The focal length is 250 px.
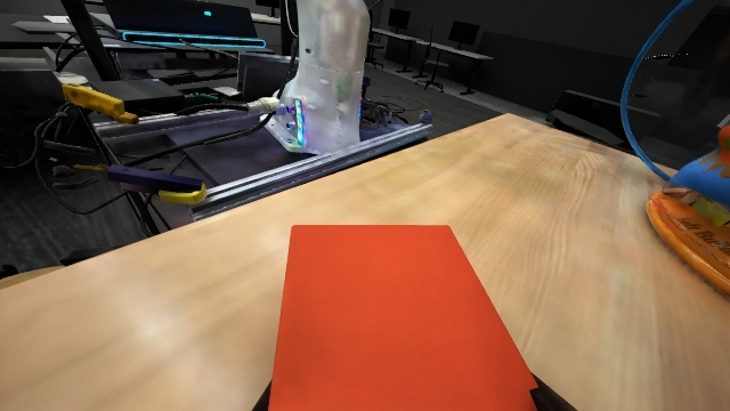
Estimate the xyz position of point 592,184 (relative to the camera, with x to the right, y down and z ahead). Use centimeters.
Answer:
(27.6, -2.6, 30.1)

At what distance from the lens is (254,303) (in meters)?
0.12

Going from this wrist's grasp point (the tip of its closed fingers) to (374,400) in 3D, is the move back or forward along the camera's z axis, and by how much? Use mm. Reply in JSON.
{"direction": "back", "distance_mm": 23}

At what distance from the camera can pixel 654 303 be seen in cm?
16.3

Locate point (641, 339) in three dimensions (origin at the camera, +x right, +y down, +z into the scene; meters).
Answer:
(0.155, 0.075, 0.140)

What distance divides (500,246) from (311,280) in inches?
6.24

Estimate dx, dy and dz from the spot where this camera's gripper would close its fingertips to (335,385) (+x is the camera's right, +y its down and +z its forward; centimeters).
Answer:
(-1.8, -1.7, -2.2)

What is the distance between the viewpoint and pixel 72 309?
107 mm

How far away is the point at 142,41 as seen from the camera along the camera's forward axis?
0.65 m

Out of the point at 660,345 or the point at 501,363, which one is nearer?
the point at 501,363

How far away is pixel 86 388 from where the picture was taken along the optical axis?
88 millimetres

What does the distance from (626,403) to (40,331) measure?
250 millimetres

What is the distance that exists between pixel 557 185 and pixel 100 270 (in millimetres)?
388

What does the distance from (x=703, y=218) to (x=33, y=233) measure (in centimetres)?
211.8

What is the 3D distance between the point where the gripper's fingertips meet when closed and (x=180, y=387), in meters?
0.08

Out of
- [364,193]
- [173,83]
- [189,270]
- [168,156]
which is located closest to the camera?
[189,270]

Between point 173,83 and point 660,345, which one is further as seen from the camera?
point 173,83

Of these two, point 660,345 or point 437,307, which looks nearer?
point 437,307

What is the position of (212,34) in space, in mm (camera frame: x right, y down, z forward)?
(-477, -534, 779)

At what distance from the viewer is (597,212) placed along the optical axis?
0.810 feet

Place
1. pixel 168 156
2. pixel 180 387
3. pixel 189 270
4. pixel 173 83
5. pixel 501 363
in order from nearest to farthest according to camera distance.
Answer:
pixel 501 363 → pixel 180 387 → pixel 189 270 → pixel 168 156 → pixel 173 83

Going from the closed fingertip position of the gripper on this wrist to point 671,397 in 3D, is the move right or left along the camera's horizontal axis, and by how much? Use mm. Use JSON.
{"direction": "right", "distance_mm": 133}

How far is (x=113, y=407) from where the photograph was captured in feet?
0.28

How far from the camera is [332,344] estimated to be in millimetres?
63

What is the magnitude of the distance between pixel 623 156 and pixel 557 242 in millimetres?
364

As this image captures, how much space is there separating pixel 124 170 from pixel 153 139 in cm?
25.4

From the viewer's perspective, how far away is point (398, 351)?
6.4 centimetres
